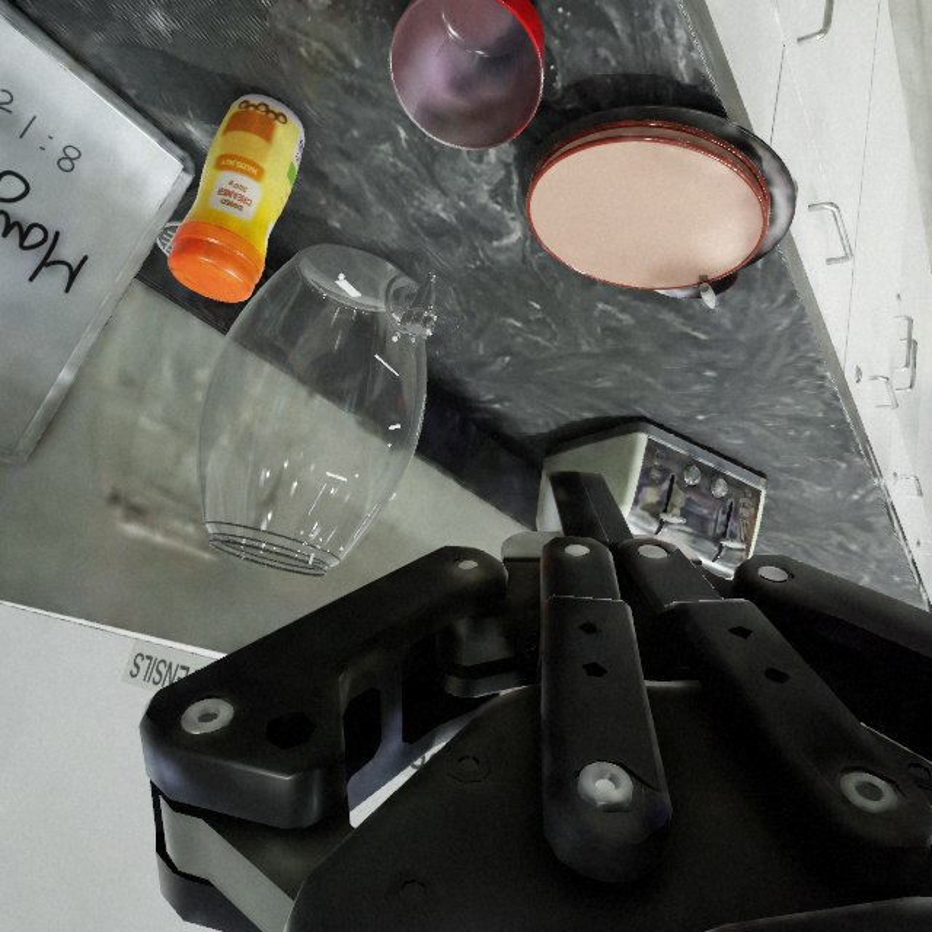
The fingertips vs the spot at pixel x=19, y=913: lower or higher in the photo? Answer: In the photo, the fingertips appear higher than the spot at pixel x=19, y=913.
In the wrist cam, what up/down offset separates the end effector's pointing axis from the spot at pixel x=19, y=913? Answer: A correction of 18.4 cm down.
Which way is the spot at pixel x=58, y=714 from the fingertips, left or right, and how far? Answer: About 18.8 cm to the left.
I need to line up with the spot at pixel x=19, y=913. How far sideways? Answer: Estimate: 18.7 cm to the left.
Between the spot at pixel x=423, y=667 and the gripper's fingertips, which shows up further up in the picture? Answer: In the picture, the gripper's fingertips appear further up.
